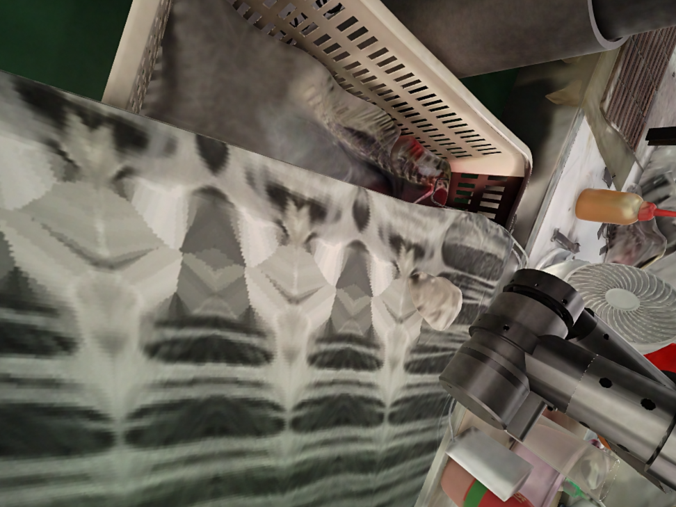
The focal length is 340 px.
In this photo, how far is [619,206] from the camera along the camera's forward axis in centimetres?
62.9

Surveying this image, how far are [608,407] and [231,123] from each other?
0.474 metres

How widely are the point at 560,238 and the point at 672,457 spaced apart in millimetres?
562

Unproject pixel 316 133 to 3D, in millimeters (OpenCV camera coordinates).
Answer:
(-32, -181, 514)

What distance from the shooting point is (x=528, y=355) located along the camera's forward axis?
25.4cm

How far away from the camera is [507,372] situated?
251 millimetres

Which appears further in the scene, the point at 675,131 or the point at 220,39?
the point at 675,131

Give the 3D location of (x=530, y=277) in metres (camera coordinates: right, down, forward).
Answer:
(0.162, 0.020, 0.285)

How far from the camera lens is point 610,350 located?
0.919ft

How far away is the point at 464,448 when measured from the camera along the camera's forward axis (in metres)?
0.619

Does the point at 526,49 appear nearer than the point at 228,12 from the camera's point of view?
Yes

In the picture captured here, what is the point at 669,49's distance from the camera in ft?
2.422

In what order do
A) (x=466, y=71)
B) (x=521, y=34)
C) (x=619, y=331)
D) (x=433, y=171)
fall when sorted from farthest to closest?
(x=433, y=171), (x=619, y=331), (x=466, y=71), (x=521, y=34)

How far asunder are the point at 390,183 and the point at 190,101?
1.139ft

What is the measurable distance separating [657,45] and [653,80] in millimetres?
66

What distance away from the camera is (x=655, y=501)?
4.511 ft

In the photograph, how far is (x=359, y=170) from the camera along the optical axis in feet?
1.918
